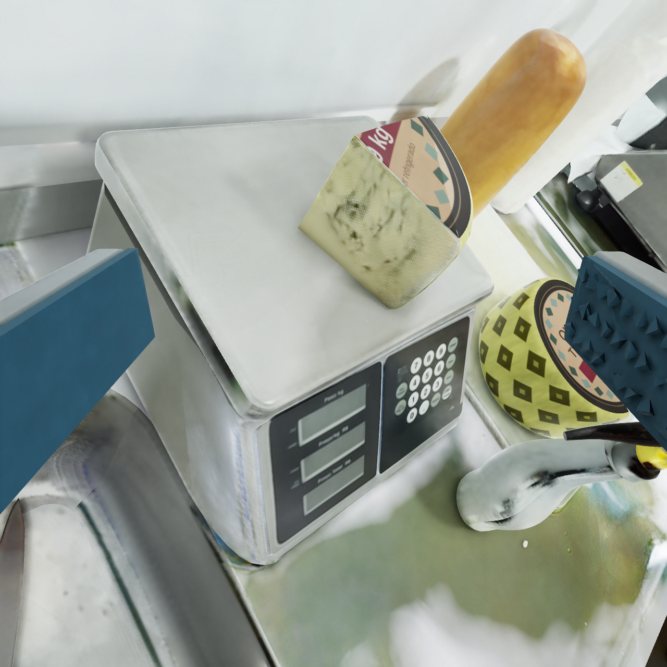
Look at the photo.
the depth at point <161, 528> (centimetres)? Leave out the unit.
46.6
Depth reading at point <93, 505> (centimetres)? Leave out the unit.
56.0
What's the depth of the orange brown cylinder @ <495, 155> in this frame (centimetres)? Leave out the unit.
57.4
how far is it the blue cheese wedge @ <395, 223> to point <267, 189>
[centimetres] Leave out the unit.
11.4
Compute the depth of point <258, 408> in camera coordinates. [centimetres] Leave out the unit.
27.7
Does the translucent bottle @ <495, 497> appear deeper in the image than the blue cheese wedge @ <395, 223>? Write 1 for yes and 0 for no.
1
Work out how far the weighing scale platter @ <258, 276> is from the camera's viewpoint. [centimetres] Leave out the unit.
32.1
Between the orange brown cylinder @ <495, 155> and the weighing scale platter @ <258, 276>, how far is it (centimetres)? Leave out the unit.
40.3
